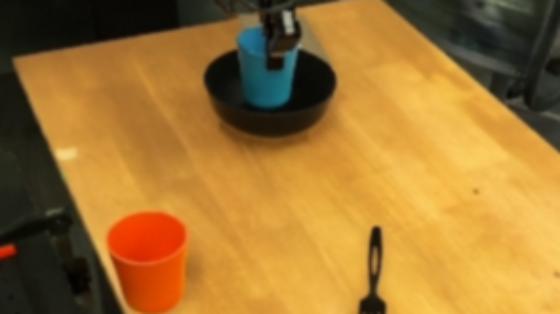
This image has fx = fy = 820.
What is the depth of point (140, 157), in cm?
102.6
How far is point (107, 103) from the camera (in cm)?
110.9
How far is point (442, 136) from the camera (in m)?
1.11
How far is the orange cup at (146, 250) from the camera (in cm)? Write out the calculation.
Physical span ≈ 10.2 cm
Endpoints: (146, 211), (146, 313)
Apparent span = 313 − 211 = 102 px
Depth = focal length × physical span / apparent span = 820 × 10.2 / 102 = 82.0 cm
